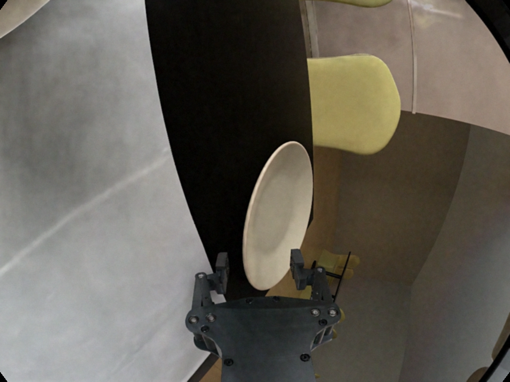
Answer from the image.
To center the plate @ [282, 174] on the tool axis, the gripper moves 3.1 cm to the right and 4.5 cm up.
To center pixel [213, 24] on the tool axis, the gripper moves 3.4 cm to the left and 18.8 cm up.
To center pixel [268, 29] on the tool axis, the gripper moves 1.3 cm to the right and 21.2 cm up.
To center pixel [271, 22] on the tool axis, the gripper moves 1.7 cm to the right and 22.4 cm up.
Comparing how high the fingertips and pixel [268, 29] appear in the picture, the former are lower.
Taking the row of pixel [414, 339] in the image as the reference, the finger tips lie above it.
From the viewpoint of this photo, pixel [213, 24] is 12.6 cm away.
